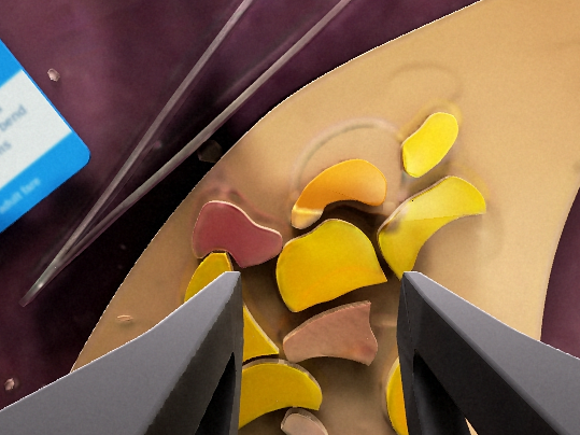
Is the pale pink crescent located at (308, 430) nearer than 2.8 in to the camera or not?
A) Yes
B) No
B

How far off is the metal tweezers located at (82, 233) from whoever took this picture?
A) 26 in
B) 12 in
C) 6 in
D) 57 in
C

Please tell me the depth of pixel (559, 141) as seen from the camera.
A) 6 in
B) 3 in
C) 1 in
A

Please report the distance between the lens and pixel (191, 97).
A) 6 in
B) 14 in
C) 9 in
D) 23 in
A

